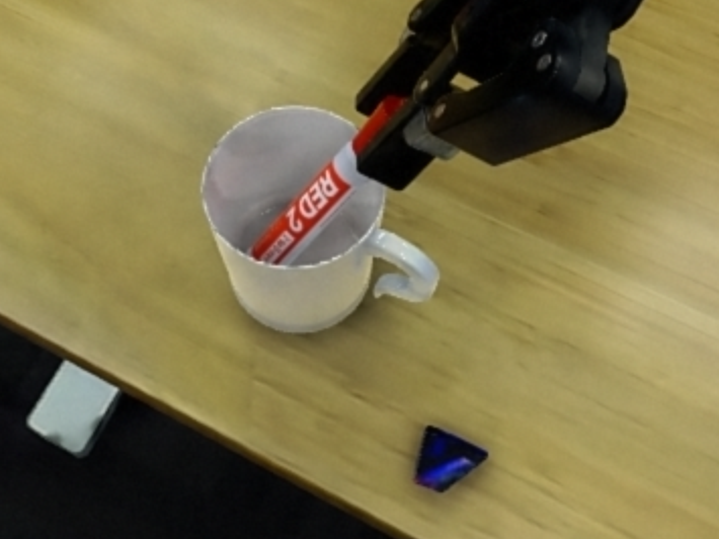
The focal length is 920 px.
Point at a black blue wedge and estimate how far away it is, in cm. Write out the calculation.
Pixel: (444, 471)
Edge pixels: (435, 490), (458, 437)
Size in pixels = sqrt((458 - 435)^2 + (490 - 437)^2) = 58 px
Real size ≈ 2.6 cm
Distance = focal length * real size / size in pixels = 920 * 2.6 / 58 = 41.2 cm
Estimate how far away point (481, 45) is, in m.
0.291
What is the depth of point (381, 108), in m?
0.337
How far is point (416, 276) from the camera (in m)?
0.362
